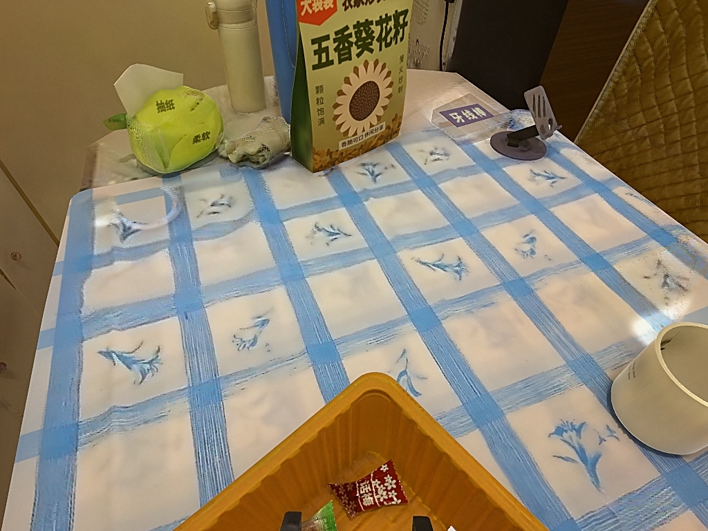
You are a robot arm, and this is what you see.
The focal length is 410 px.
Q: Report the depth value at the spot at pixel column 352, row 496.
A: The depth at the spot at pixel column 352, row 496 is 0.304 m.
Q: Report the depth value at the clear box at column 454, row 119.
A: The depth at the clear box at column 454, row 119 is 0.694 m.
Q: Report the depth value at the sunflower seed bag at column 346, row 100.
A: The depth at the sunflower seed bag at column 346, row 100 is 0.567 m.
Q: Report the depth value at the red patterned candy at column 382, row 482.
A: The depth at the red patterned candy at column 382, row 482 is 0.316 m.
Q: Report the depth value at the cream insulated bottle at column 246, row 39.
A: The depth at the cream insulated bottle at column 246, row 39 is 0.670 m.
Q: Report the depth value at the metal stand at column 511, row 147.
A: The depth at the metal stand at column 511, row 147 is 0.672 m.
Q: From where the camera is, is the spot at pixel column 365, row 515 the more distant one compared to the yellow-green tissue pack at column 156, row 131? Return a boolean.
A: False
Q: What's the camera's distance to the crumpled beige-grey cloth at column 260, row 146?
A: The camera is separated from the crumpled beige-grey cloth at column 260, row 146 by 0.606 m.
